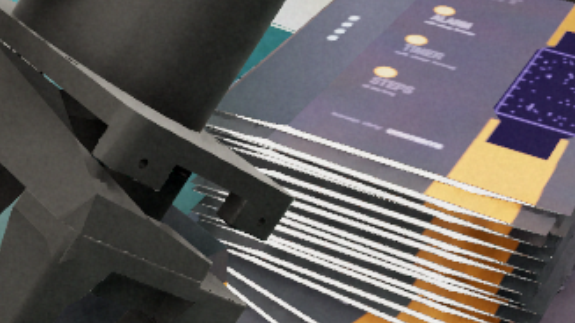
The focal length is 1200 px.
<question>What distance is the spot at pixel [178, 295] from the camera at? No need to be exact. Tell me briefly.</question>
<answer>0.28 meters, roughly.</answer>
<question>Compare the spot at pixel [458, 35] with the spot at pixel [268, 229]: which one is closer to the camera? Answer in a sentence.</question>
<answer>The spot at pixel [268, 229] is nearer.</answer>
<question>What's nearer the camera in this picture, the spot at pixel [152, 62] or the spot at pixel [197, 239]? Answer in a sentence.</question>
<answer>The spot at pixel [152, 62] is closer.</answer>
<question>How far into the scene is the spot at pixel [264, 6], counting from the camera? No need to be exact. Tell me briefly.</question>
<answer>Approximately 0.29 meters.</answer>
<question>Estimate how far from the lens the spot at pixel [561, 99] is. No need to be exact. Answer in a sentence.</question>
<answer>It's about 0.49 meters away.</answer>
